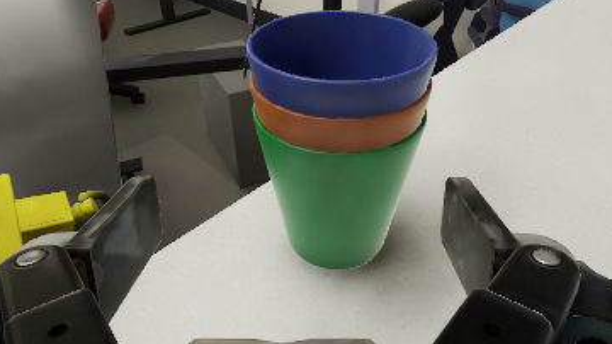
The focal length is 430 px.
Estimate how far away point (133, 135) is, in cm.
184.5
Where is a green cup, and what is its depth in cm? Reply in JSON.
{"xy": [337, 200], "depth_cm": 17.5}
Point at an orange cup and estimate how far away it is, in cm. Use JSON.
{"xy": [332, 135], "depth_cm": 15.5}
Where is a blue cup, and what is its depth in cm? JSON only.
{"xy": [311, 48], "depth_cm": 21.2}
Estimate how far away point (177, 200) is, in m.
1.50
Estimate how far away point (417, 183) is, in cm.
27.0
